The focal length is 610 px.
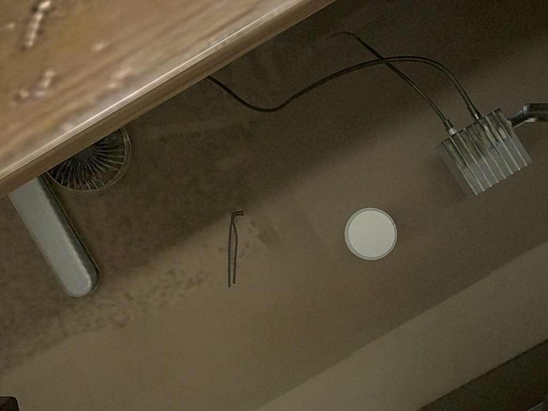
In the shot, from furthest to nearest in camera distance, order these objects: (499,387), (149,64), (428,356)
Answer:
(428,356), (499,387), (149,64)

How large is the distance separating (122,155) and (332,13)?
47.2cm

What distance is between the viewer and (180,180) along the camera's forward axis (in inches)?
45.23

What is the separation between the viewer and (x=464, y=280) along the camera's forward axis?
3.615 ft

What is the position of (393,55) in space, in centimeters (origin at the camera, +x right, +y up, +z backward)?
(22.3, 27.9, -113.4)

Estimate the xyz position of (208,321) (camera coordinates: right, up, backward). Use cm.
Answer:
(-12.2, -21.5, -113.0)

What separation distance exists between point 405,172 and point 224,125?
349 mm

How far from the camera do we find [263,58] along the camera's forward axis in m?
1.151

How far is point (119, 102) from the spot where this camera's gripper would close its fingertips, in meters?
0.191

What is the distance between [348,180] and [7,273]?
0.670 m

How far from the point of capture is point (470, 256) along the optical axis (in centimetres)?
110.4

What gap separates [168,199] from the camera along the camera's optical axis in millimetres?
1148

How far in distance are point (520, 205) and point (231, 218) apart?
0.526 metres

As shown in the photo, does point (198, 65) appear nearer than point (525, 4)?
Yes

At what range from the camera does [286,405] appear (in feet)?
3.646

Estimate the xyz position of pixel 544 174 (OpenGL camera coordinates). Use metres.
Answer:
(0.490, 0.056, -1.102)

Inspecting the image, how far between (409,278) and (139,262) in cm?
50.1

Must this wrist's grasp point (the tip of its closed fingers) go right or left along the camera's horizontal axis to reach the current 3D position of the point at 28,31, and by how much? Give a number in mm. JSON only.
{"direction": "left", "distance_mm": 110}

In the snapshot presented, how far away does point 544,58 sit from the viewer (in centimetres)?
111.4

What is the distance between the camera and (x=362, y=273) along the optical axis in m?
1.115

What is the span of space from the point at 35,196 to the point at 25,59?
923 millimetres

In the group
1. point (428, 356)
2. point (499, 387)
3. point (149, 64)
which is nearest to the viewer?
point (149, 64)

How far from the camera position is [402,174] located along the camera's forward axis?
1.120m

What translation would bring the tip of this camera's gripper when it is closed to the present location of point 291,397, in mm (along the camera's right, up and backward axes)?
(31, -313, -1004)

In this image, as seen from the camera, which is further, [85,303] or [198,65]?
[85,303]

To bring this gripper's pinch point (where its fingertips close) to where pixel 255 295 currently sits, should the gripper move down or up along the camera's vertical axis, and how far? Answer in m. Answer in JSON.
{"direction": "down", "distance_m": 0.127}
